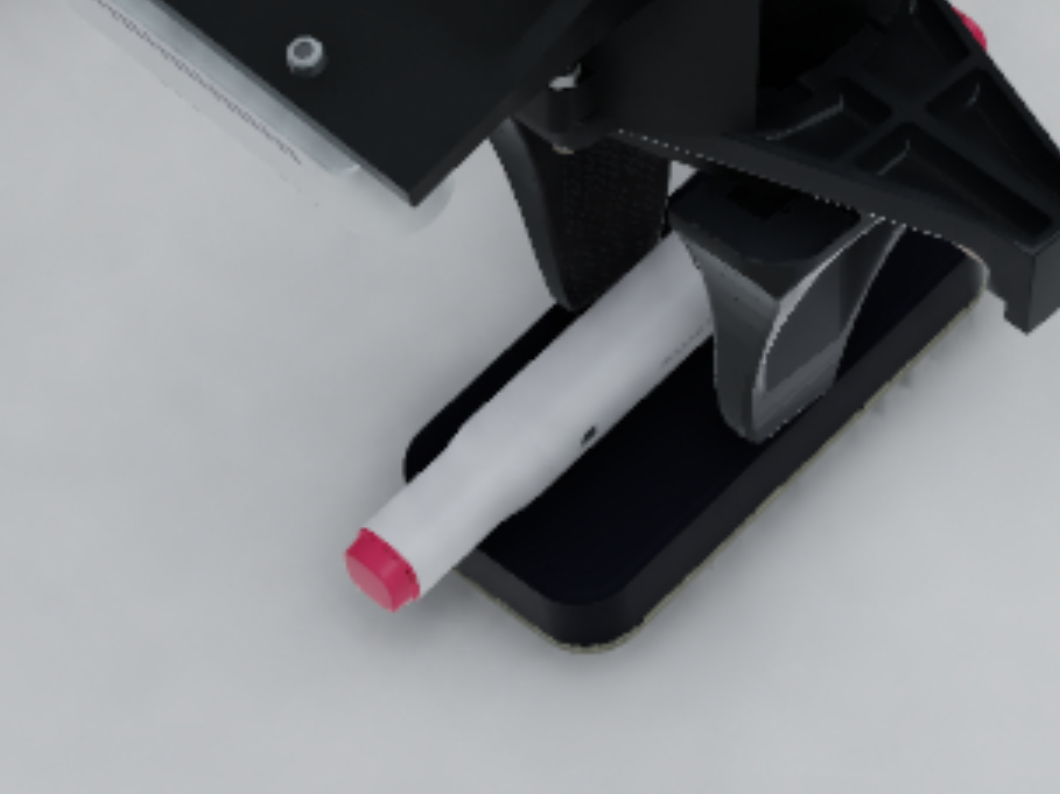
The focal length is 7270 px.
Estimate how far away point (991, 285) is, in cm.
117.5
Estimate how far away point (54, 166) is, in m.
1.343
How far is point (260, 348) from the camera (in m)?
1.314
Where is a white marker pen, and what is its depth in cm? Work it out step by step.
Location: (568, 417)
Opposite edges: (577, 319), (646, 393)
Apparent size = √((646 - 577)² + (393 - 319)²) = 101 px
Actual size ≈ 1.8 cm
Depth = focal length × actual size / apparent size = 7270 × 1.8 / 101 = 129.6 cm
